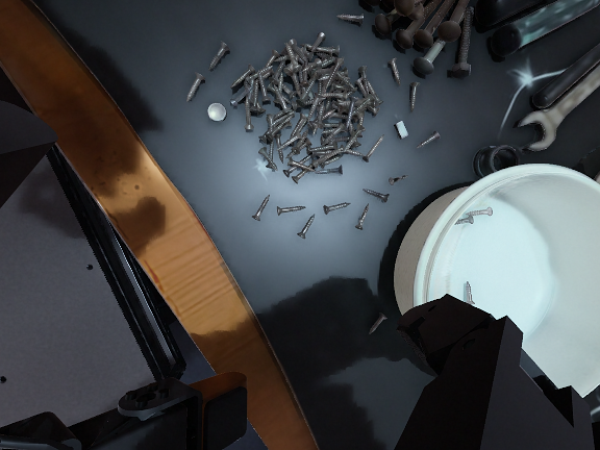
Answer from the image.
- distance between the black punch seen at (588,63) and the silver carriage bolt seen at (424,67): 0.124 metres
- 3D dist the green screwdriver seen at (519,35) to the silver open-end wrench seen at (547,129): 0.068 metres
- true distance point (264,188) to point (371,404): 0.171 metres
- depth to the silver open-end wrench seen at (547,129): 0.223 metres
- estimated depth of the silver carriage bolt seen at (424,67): 0.209 metres
